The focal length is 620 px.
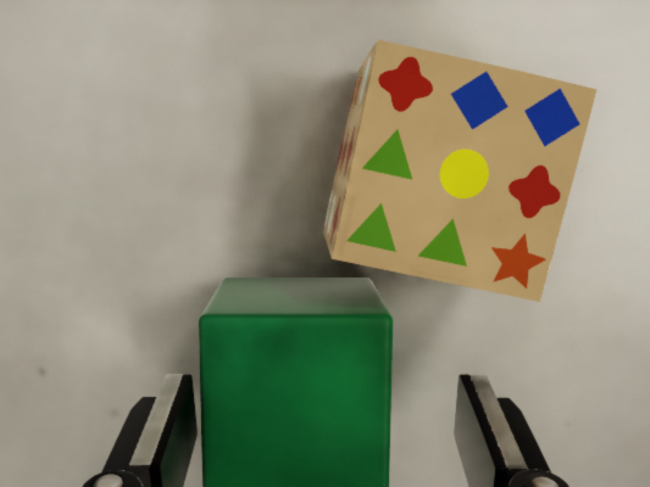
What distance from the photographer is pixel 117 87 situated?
193 millimetres

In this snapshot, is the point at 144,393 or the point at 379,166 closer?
the point at 379,166

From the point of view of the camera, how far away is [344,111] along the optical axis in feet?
0.648

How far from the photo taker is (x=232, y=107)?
0.643 feet

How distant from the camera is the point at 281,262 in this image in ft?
0.669

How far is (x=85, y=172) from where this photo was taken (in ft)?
0.646

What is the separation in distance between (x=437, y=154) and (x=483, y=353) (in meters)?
0.091

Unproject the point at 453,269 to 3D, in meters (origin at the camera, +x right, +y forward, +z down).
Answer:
(0.031, 0.152, 0.006)

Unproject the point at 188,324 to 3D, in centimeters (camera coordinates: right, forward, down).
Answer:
(-4.6, 20.6, 2.7)

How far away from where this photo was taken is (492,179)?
0.487ft

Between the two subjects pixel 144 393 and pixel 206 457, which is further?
pixel 144 393

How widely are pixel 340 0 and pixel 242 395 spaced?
0.123 m

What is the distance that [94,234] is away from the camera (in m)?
0.200

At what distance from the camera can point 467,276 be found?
0.499 ft

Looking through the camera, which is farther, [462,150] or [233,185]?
[233,185]

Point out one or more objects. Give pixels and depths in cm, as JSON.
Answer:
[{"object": "patterned cube", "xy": [429, 202], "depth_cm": 14.9}]

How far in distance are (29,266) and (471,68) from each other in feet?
0.494

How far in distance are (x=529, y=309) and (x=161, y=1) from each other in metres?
0.156
